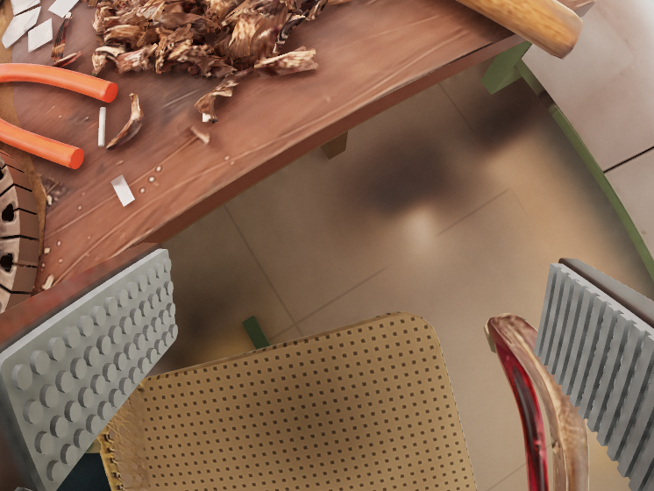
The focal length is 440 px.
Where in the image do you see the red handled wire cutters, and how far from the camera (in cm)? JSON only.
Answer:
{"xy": [95, 88], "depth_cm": 20.4}

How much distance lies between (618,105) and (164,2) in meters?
0.775

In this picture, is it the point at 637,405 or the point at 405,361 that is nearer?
the point at 637,405

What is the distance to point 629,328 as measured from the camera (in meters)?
0.056

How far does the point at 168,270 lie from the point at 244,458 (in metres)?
0.443

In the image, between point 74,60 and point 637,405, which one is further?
point 74,60

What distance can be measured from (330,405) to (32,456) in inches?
17.75

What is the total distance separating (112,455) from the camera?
45.6 centimetres

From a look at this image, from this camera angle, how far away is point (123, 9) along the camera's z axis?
0.713ft

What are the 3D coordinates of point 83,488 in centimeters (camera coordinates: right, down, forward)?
(-47.5, 46.1, 66.5)

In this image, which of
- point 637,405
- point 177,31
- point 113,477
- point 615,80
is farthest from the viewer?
point 615,80

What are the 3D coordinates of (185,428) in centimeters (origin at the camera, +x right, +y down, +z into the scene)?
(-16.6, 21.0, 46.2)

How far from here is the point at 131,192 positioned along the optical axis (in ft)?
0.676

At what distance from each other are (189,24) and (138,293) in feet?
0.616

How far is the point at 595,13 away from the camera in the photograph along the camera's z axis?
0.572 meters

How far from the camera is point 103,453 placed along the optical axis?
456 mm

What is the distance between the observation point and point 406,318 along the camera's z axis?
47.8 centimetres

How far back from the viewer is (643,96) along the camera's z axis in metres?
0.582
